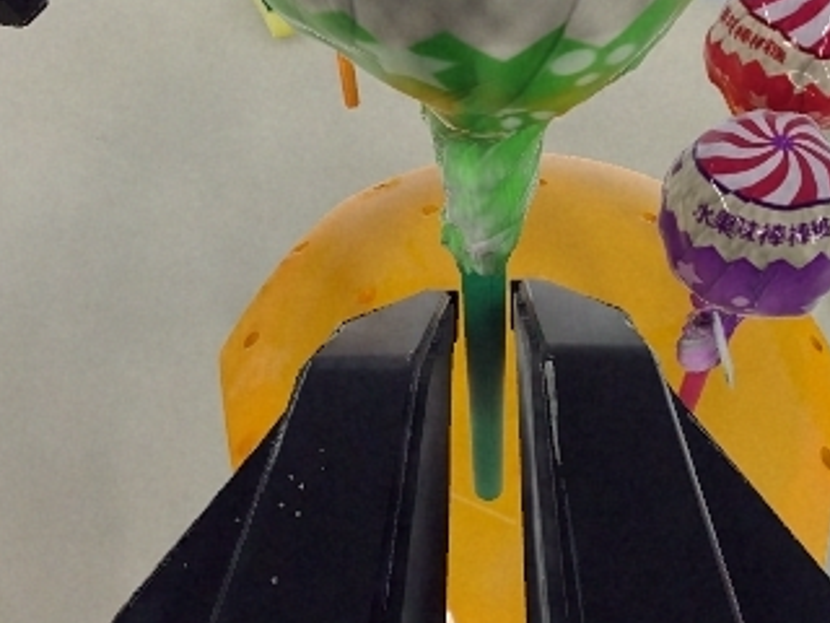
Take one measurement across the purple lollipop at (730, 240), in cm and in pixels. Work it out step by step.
Actual span: about 2.5 cm
Opposite edges: (666, 174), (804, 316)
Apparent span = sqrt((804 - 666)^2 + (316 - 174)^2) = 198 px
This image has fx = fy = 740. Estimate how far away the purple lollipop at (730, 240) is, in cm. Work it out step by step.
Depth = focal length * actual span / apparent span = 740 * 2.5 / 198 = 9.3 cm
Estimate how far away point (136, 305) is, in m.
0.433
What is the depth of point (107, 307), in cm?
43.1
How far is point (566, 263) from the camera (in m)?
0.163
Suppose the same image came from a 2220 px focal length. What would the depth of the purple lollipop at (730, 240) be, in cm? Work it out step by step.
Depth = focal length * actual span / apparent span = 2220 * 2.5 / 198 = 28.0 cm
